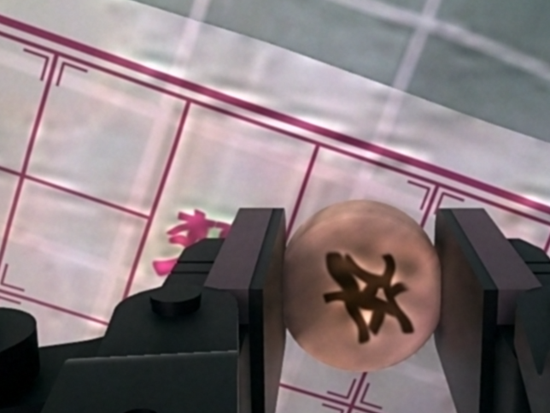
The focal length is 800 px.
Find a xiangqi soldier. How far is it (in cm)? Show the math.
Pixel: (338, 282)
Endpoints: (361, 199), (361, 371)
Span in the image = 371 - 199 = 172 px
Physical span ≈ 2.6 cm
Depth = focal length × physical span / span in the image = 800 × 2.6 / 172 = 12.1 cm
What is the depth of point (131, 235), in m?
0.187
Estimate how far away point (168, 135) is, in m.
0.182
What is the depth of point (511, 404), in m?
0.080
